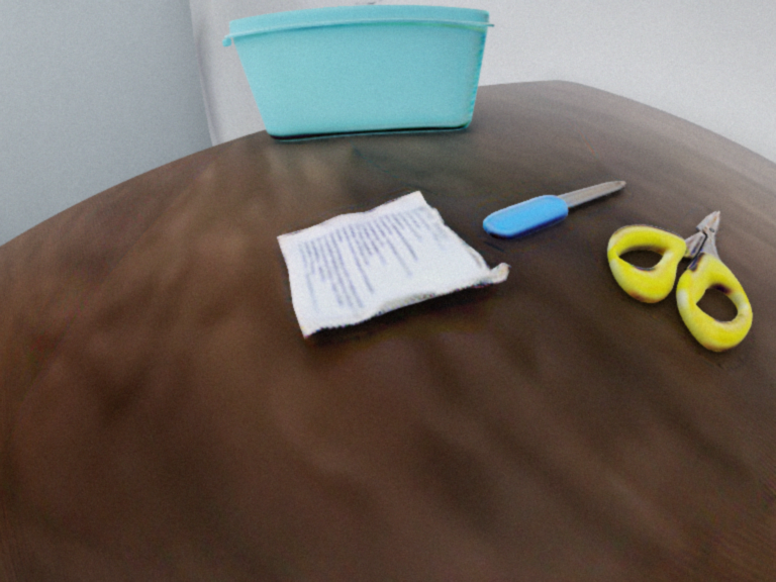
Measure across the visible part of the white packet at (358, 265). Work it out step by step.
Physical size ≈ 4.5 cm
Edges: (290, 286), (459, 236)
Size in pixels = sqrt((459 - 290)^2 + (286 - 236)^2) = 176 px
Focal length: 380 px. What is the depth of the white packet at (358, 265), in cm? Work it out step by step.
Depth = focal length * physical size / size in pixels = 380 * 4.5 / 176 = 9.7 cm
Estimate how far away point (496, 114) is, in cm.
22.9
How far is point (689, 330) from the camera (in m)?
0.08
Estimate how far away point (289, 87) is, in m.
0.16
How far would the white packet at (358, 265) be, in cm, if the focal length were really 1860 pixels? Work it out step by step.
Depth = focal length * physical size / size in pixels = 1860 * 4.5 / 176 = 47.6 cm
